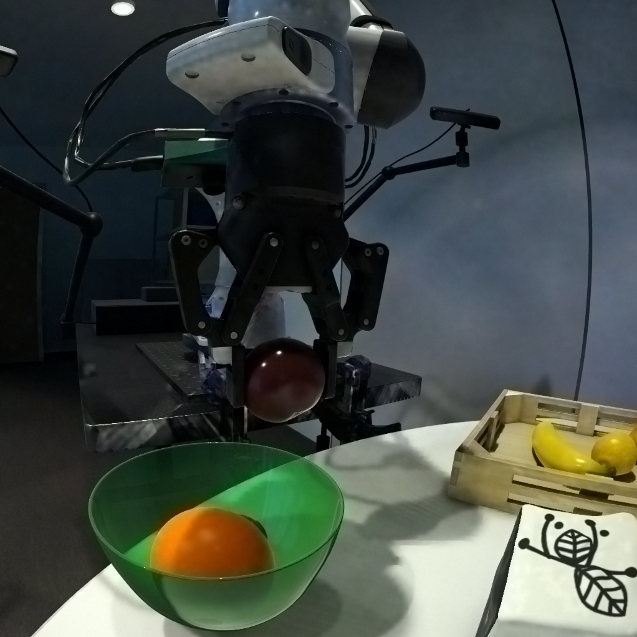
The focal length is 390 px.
(1) Compute the depth of the green bowl near (251, 480) in camera coordinates. Measure in millimeters. Tell me briefly.
Solution: Estimated at 275 millimeters.
(2) How far do you reckon the green bowl near (251, 480) is from the dark plum near (272, 374) in millimeters? Tell me briefly.
Solution: Somewhere around 111 millimeters.
(3) what is distance of the spot at (575, 187) to the camera
Measure in millimeters. Tell me briefly.
Solution: That's 1016 millimeters.
(4) The dark plum near (272, 374) and the spot at (469, 353): which one is nearer to the camera? Tell me briefly.
Solution: Going with the dark plum near (272, 374).
(5) How far does the spot at (560, 354) lie from the point of view of this shot in millimeters? Tell me briefly.
Solution: That's 1091 millimeters.
(6) Give me the range from the camera to the spot at (560, 272). Measure in millimeters. Tell me briefly.
Solution: Around 1087 millimeters.
